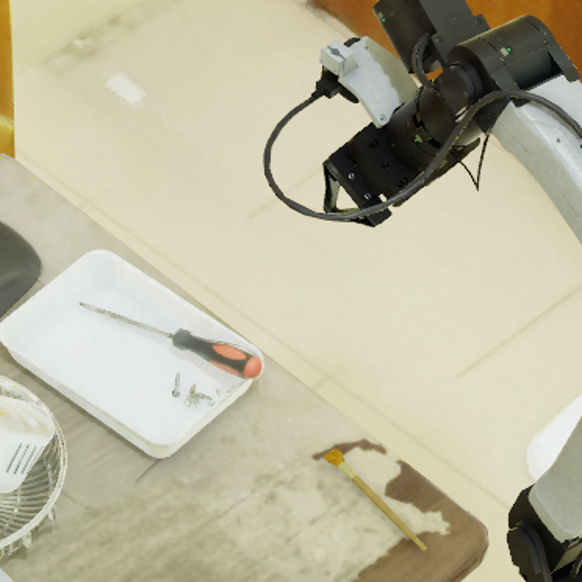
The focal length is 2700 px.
Give me the direct distance from the small wooden brush at column 334, row 457 to the white motor cover at column 2, row 448.
Answer: 0.30 m
From the camera's point of view, which is nearer: point column 396, row 188 or point column 43, row 337?
Answer: point column 396, row 188
What depth would a depth sensor at the camera report for the small wooden brush at column 334, row 457?
Answer: 2.43 m
how far apart point column 177, row 448 and point column 247, row 382
Answer: 0.09 m
Depth to the white motor cover at column 2, row 448, please.
Answer: 2.34 m
